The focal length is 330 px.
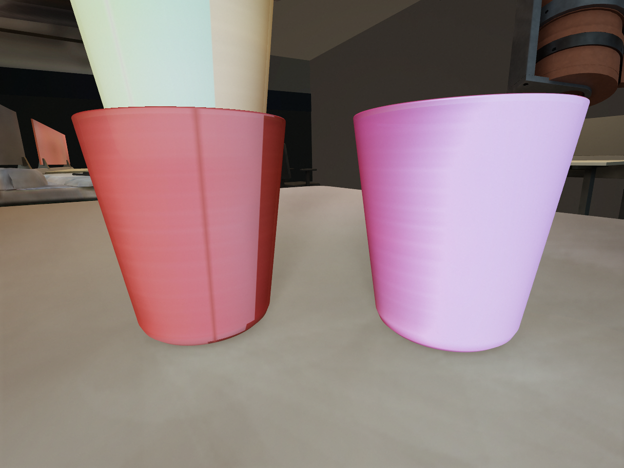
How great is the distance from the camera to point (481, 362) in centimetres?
11.3

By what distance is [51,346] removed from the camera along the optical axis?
0.128 metres

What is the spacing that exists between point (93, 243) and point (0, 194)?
2.529ft

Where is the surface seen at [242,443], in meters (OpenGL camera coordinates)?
(-0.017, -0.053, -0.082)

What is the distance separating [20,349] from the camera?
0.416 ft

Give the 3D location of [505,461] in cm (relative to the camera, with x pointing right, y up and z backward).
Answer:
(4.5, -5.3, -7.6)

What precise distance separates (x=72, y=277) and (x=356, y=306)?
0.585 feet

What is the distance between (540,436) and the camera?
0.271 ft

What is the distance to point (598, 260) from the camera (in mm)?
216

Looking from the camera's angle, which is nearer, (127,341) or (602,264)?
(127,341)

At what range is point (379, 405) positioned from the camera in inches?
3.70

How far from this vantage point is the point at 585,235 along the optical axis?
0.928 feet

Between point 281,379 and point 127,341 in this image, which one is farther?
point 127,341

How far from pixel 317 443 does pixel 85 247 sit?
27.9 cm

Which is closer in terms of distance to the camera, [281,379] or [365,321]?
[281,379]

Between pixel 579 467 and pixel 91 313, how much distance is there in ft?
0.607

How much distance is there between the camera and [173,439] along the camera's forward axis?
0.084 m
